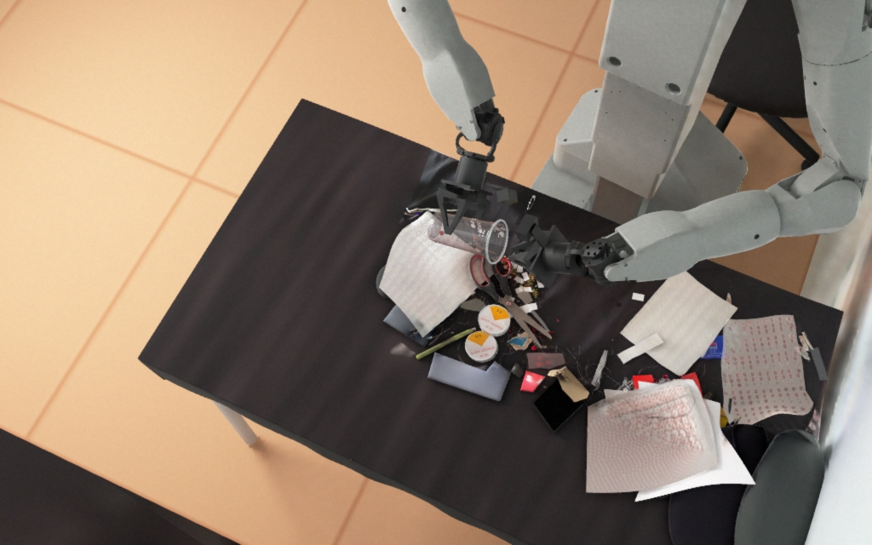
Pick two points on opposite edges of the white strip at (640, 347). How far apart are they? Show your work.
Physical span ~ 9.1 cm
Endpoints: (619, 359), (659, 337)
Apparent span = sqrt((659 - 619)**2 + (359 - 337)**2) = 46 px
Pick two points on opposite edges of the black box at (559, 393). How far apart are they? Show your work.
Physical span ~ 10.3 cm
Endpoints: (539, 414), (576, 378)
Apparent span = sqrt((576 - 539)**2 + (414 - 378)**2) = 52 px
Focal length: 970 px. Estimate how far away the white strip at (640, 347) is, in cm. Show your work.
Depth = focal length * physical span / apparent span = 970 * 9.1 / 46 = 191.9 cm
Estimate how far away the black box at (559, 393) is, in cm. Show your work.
Depth = focal length * physical span / apparent span = 970 * 10.3 / 52 = 192.1 cm
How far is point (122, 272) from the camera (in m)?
2.849
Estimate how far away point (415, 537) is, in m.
2.509
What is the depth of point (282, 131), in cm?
216.3
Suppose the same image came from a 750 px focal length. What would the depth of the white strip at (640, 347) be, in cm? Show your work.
Depth = focal length * physical span / apparent span = 750 * 9.1 / 46 = 148.4 cm
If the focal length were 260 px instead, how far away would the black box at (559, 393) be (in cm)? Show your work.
Depth = focal length * physical span / apparent span = 260 * 10.3 / 52 = 51.5 cm
